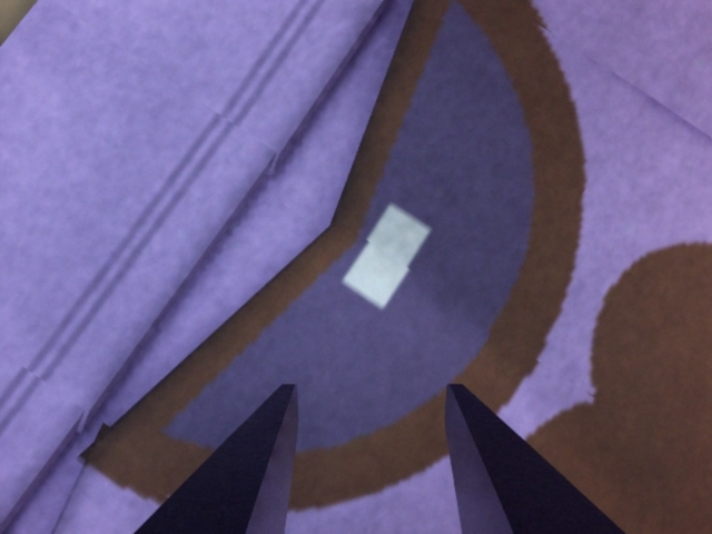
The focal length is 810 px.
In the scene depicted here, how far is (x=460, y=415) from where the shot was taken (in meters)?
0.137

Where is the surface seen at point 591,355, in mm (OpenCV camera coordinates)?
(62, 23, 213)

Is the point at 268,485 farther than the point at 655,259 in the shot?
No

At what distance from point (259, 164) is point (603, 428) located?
113mm

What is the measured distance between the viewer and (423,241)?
0.213m

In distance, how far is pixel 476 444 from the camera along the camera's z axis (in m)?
0.125

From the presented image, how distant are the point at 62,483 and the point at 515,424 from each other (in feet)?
0.378

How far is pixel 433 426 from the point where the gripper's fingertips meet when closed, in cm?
6.0

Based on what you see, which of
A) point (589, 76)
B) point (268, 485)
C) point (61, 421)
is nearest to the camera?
point (268, 485)

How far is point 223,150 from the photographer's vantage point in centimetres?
21.1

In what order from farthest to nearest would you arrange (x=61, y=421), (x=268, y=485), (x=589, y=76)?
1. (x=589, y=76)
2. (x=61, y=421)
3. (x=268, y=485)

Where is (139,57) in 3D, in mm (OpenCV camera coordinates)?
(-57, -55, 212)

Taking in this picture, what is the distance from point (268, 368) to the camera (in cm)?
20.5

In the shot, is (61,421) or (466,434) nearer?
(466,434)

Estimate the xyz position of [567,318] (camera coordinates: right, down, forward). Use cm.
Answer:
(5.6, 1.4, 21.3)

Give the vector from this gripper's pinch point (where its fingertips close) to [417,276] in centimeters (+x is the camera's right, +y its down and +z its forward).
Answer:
(1.3, -2.3, 6.0)

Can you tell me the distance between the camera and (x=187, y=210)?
208mm

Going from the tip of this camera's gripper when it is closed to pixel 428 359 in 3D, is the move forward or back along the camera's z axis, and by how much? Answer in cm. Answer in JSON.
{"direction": "forward", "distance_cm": 5.8}

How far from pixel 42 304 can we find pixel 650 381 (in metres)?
0.157

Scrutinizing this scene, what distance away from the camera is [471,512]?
0.130 m

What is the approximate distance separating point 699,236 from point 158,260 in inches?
5.65

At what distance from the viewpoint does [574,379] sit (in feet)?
0.695

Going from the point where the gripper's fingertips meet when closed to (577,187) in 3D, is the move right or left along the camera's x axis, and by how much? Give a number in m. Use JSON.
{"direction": "right", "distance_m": 0.056}

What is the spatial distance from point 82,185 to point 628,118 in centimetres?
14.5

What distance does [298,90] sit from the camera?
0.703 feet

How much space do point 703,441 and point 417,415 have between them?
7.6cm

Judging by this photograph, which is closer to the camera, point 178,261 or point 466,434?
point 466,434
